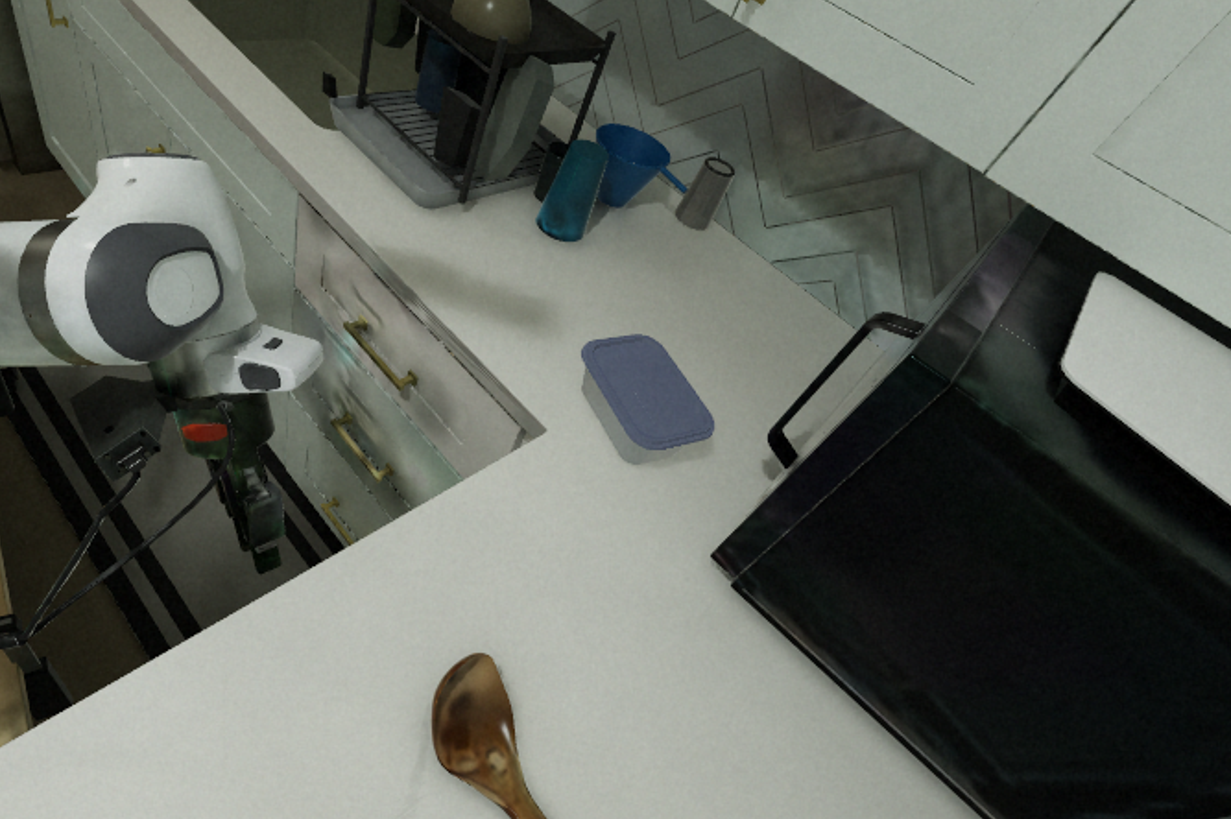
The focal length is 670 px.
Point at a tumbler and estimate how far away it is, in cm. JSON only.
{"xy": [722, 174], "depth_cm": 112.9}
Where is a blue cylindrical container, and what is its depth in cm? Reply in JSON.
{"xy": [569, 198], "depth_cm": 100.5}
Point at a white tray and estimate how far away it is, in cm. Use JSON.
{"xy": [1211, 419], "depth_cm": 48.4}
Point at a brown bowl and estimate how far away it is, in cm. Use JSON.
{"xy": [499, 10], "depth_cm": 88.0}
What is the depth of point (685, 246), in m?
1.153
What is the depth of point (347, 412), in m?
1.202
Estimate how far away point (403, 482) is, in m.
1.147
